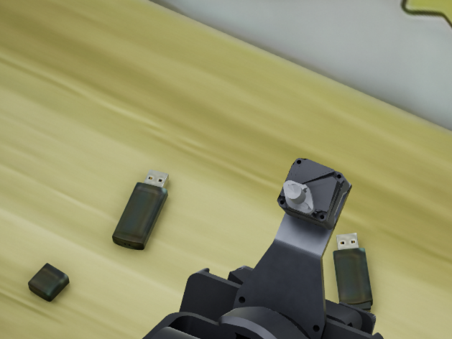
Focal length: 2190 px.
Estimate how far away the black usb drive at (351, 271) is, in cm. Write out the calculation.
True size ≈ 1.9 cm
Opposite edges: (334, 274), (368, 270)
Apparent size = √((368 - 334)² + (274 - 270)²) = 34 px
Distance = focal length × true size / apparent size = 2190 × 1.9 / 34 = 122.4 cm
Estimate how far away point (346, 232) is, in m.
1.253
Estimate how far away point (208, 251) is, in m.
1.250
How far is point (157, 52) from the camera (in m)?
1.337
